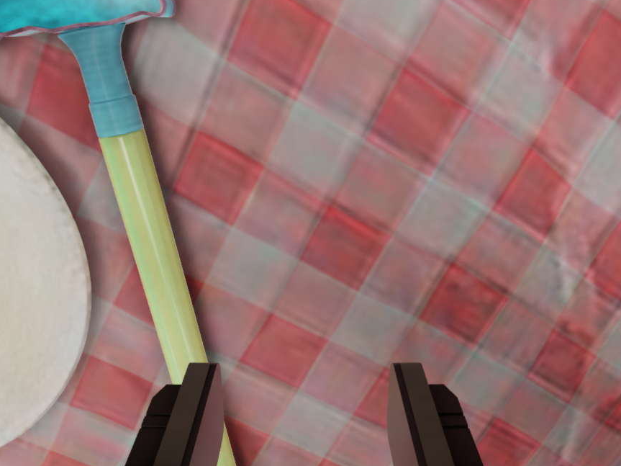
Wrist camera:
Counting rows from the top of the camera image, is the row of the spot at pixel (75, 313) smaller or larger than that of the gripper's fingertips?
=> smaller
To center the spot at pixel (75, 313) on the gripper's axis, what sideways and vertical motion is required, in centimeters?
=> left by 9.9 cm, down by 3.6 cm
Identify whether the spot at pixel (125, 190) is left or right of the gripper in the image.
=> left
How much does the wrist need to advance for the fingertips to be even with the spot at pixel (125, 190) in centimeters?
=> 10.8 cm
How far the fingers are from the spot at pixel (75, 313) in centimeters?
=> 15.1 cm
